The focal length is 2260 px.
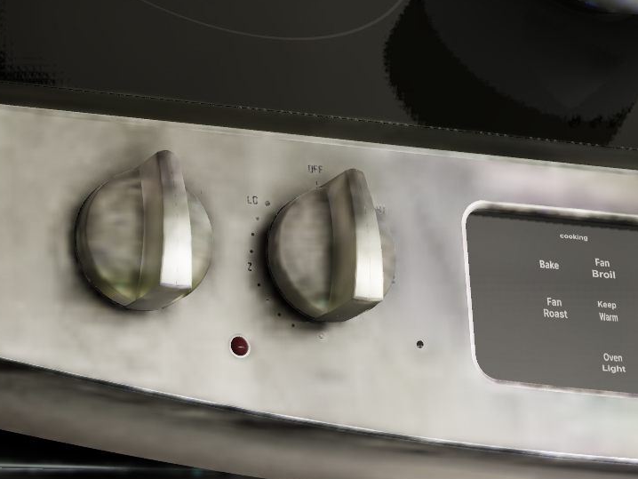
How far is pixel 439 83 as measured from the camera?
95.8cm

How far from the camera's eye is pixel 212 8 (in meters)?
0.930

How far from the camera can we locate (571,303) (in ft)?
3.079

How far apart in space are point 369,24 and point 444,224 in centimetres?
10.7

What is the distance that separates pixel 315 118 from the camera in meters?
0.906

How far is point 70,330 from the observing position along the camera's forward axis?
2.685 feet

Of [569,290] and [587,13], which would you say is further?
[587,13]

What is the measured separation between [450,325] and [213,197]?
0.366ft

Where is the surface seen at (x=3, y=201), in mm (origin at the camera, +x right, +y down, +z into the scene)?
(-114, -14, 818)

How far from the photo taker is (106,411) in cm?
83.5

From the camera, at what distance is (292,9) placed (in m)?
0.952

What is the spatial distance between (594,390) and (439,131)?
12.4 cm

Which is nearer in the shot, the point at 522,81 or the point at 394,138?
the point at 394,138

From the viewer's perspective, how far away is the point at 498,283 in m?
0.923

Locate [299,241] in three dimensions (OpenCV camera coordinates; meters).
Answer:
(-0.008, 0.001, 0.855)

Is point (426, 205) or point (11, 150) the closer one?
point (11, 150)

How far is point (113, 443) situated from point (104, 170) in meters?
0.104

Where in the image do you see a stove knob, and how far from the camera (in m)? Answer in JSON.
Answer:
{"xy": [349, 255], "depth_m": 0.846}
